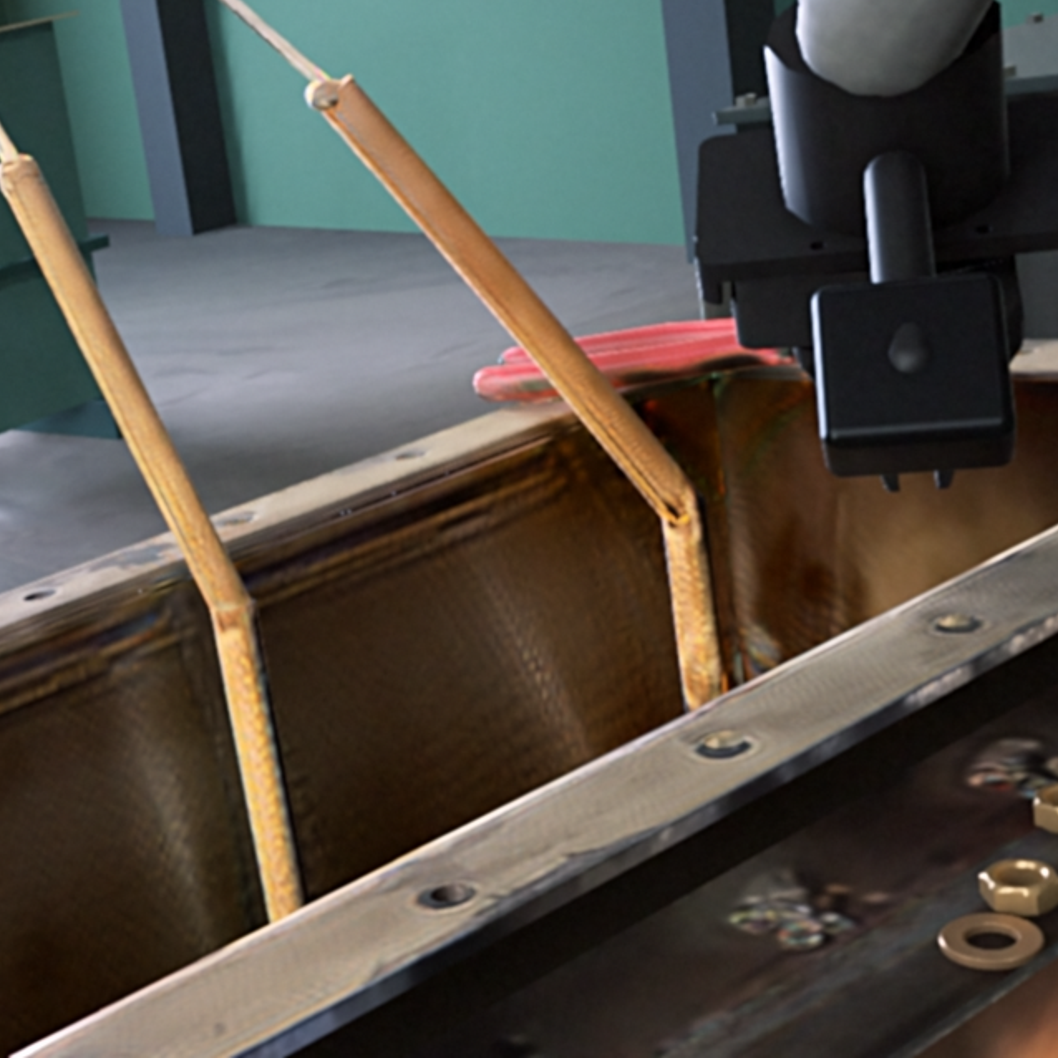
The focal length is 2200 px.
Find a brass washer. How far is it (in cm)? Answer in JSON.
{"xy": [1019, 929], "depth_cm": 51.6}
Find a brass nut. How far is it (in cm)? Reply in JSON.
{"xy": [1015, 883], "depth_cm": 53.8}
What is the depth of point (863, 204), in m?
0.554
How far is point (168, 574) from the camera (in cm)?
80.1
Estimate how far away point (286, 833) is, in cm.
79.6
